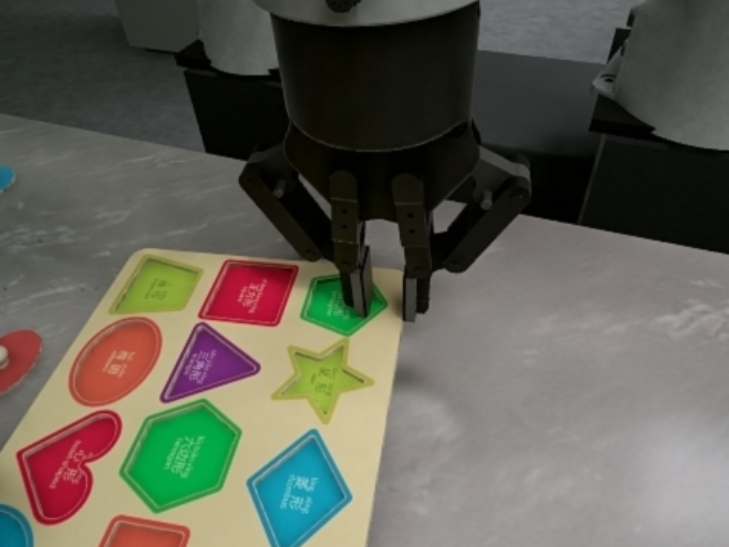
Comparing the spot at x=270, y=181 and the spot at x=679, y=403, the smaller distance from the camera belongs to the spot at x=270, y=181.
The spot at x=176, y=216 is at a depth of 0.429m.
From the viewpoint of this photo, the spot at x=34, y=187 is 0.465m away.
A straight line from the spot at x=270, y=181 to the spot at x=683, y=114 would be 0.365m long.
